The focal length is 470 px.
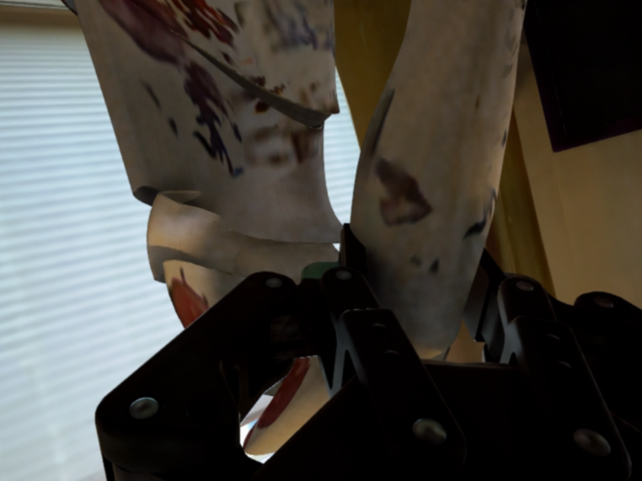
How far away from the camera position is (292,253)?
0.23 metres

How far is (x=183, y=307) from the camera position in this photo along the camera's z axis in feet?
0.61

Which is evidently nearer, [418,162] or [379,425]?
[379,425]

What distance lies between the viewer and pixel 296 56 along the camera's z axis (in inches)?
7.64

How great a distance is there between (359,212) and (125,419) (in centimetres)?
9.5

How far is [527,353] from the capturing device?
0.309 feet

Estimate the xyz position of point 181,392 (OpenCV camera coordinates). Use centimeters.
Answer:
(-2.5, 2.7, 8.4)

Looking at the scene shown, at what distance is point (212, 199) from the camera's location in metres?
0.19

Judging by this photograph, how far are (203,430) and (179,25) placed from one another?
14.4 centimetres

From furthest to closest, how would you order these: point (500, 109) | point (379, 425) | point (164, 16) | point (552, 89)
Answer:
point (552, 89) > point (164, 16) > point (500, 109) > point (379, 425)

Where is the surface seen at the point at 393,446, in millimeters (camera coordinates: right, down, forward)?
(11, 32, 72)

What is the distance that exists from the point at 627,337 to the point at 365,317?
0.213ft

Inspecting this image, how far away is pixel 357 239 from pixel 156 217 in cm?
7.7

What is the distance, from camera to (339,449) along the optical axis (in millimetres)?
77

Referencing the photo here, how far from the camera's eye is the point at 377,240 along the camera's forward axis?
0.14 meters

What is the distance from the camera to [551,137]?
4.561ft

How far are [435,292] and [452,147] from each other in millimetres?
40

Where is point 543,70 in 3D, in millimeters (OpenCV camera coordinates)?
(654, -501, 1377)

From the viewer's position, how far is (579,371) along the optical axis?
8.9cm

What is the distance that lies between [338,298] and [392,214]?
0.04 meters

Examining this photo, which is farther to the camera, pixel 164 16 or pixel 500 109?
pixel 164 16

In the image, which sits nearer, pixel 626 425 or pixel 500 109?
pixel 626 425

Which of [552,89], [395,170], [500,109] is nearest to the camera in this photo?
[500,109]
